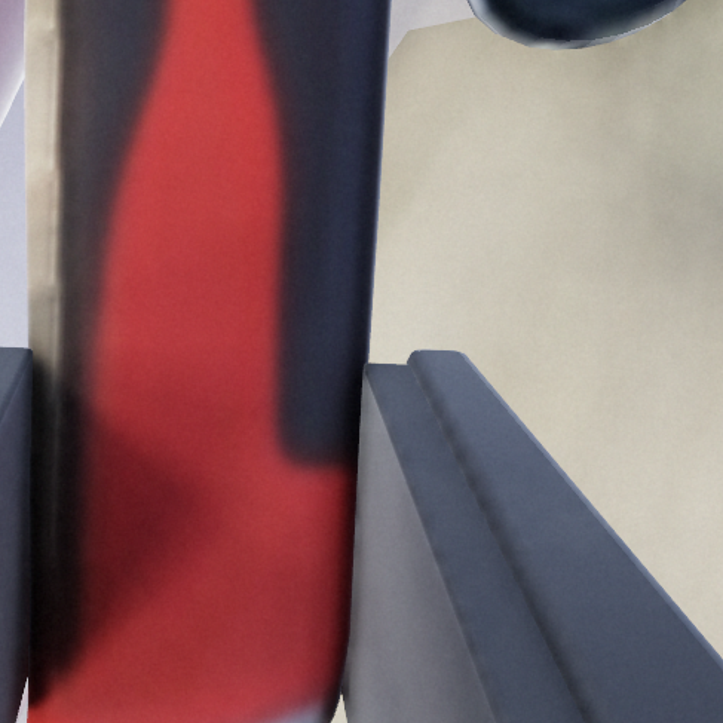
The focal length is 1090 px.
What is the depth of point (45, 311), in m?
0.070
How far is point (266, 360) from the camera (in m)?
0.069
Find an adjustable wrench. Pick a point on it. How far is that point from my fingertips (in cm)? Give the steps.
Where the fingertips would meet: pixel (192, 502), depth: about 7.7 cm
Adjustable wrench: pixel (204, 567), depth: about 6.9 cm
Ahead = object depth - fingertip depth = 6.9 - 7.7 = -0.8 cm
Right of the fingertips: about 0.1 cm
Down from the fingertips: about 0.4 cm
Total distance = sqrt(ahead^2 + right^2 + down^2) = sqrt((-0.8)^2 + 0.1^2 + 0.4^2) = 0.9 cm
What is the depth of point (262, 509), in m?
0.069
